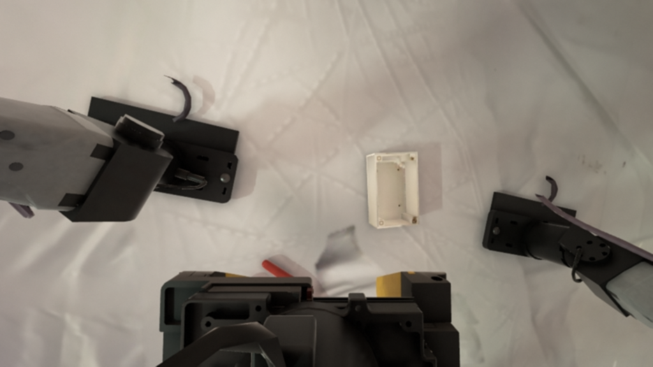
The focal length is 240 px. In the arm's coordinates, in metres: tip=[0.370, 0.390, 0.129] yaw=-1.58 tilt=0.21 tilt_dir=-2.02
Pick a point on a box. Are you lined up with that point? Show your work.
Box: at (402, 171)
Where the gripper would land: (299, 233)
Error right in the picture: about 0.166 m
Error up in the picture: about 0.095 m
Picture right, in the arm's axes = (cos(yaw), sin(yaw)) = (cos(-1.58), sin(-1.58)) = (-0.009, -1.000)
Picture up, in the arm's axes = (-sin(yaw), cos(yaw)) = (1.000, -0.009)
Move = error right * picture right + error up * picture up = 0.166 * (-0.009, -1.000) + 0.095 * (1.000, -0.009) = (0.094, -0.167) m
New position = tip + move = (0.370, 0.390) + (0.094, -0.167) = (0.464, 0.223) m
Distance to move = sqrt(0.094^2 + (-0.167)^2) = 0.192 m
Lined up (within 0.02 m)? 0.192 >= 0.02, so no
